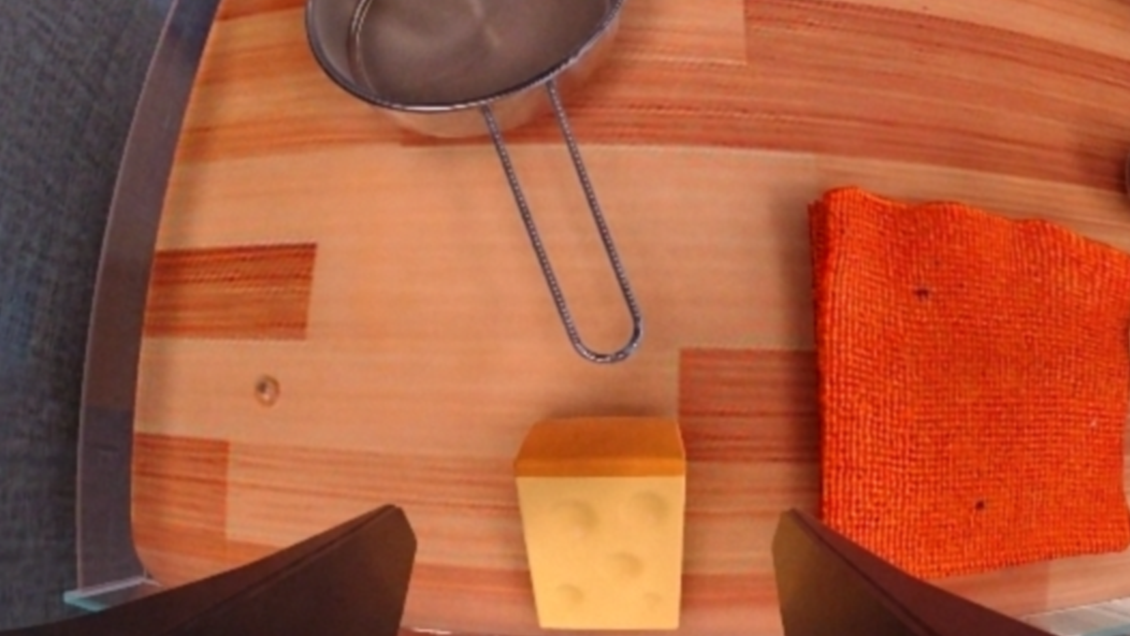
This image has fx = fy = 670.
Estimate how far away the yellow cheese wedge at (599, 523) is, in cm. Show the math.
Real size: about 3.8 cm
Endpoints: (522, 523), (683, 523)
Size in pixels = 683 - 522 = 161 px
Depth = focal length * real size / size in pixels = 670 * 3.8 / 161 = 15.8 cm
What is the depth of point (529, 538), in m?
0.154
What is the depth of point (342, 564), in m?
0.080
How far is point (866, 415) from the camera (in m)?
0.172
